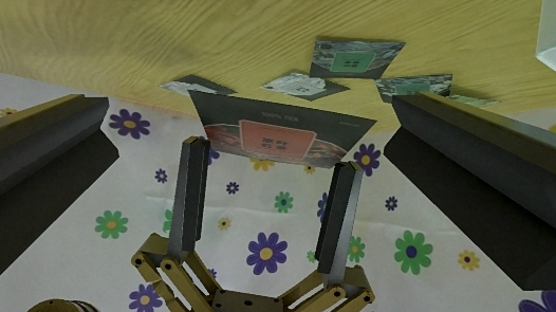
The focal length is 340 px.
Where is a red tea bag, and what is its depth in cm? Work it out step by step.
Location: (310, 142)
Edges: (200, 120), (355, 144)
Size in pixels = √((355 - 200)² + (144 - 120)²) = 157 px
True size ≈ 7.9 cm
Depth = focal length · true size / size in pixels = 340 · 7.9 / 157 = 17.1 cm
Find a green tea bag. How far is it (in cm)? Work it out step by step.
Location: (325, 52)
Edges: (311, 59), (391, 60)
Size in pixels = √((391 - 311)² + (60 - 59)²) = 80 px
True size ≈ 7.8 cm
Depth = focal length · true size / size in pixels = 340 · 7.8 / 80 = 33.1 cm
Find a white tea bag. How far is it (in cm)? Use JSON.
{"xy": [325, 88], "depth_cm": 42.3}
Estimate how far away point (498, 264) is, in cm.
6.2
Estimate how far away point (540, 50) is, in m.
0.138
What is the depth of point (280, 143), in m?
0.180
